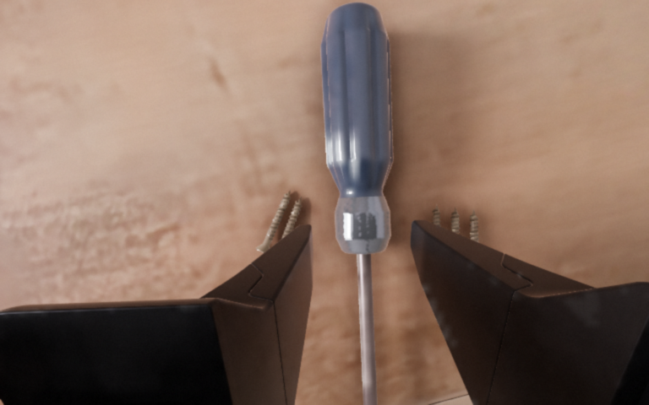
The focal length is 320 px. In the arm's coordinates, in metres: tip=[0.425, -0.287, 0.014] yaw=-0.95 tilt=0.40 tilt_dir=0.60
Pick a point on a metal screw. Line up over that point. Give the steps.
Metal screw: at (273, 225)
Going straight down, the gripper lands at: (358, 234)
Offset right in the image ≈ -0.035 m
Offset up in the image ≈ 0.004 m
Image right, in the arm's axes = (cos(yaw), sin(yaw)) = (cos(-0.95), sin(-0.95)) = (0.582, -0.813)
Image up, in the arm's axes = (-sin(yaw), cos(yaw)) = (0.813, 0.582)
Move = offset right * image right + offset up * image up = -0.035 * (0.582, -0.813) + 0.004 * (0.813, 0.582) = (-0.017, 0.031) m
New position = tip + move = (0.425, -0.287) + (-0.017, 0.031) = (0.408, -0.256) m
Length of the move = sqrt((-0.017)^2 + 0.031^2) = 0.035 m
Lined up already (within 0.02 m)? 0.035 >= 0.02, so no
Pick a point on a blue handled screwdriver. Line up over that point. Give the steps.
Blue handled screwdriver: at (370, 148)
Going straight down, the gripper lands at: (358, 234)
Offset right in the image ≈ 0.005 m
Offset up in the image ≈ 0.032 m
Image right, in the arm's axes = (cos(yaw), sin(yaw)) = (cos(-0.95), sin(-0.95)) = (0.582, -0.813)
Image up, in the arm's axes = (-sin(yaw), cos(yaw)) = (0.813, 0.582)
Move = offset right * image right + offset up * image up = 0.005 * (0.582, -0.813) + 0.032 * (0.813, 0.582) = (0.029, 0.015) m
New position = tip + move = (0.425, -0.287) + (0.029, 0.015) = (0.454, -0.272) m
Length of the move = sqrt(0.029^2 + 0.015^2) = 0.033 m
Lined up already (within 0.02 m)? 0.033 >= 0.02, so no
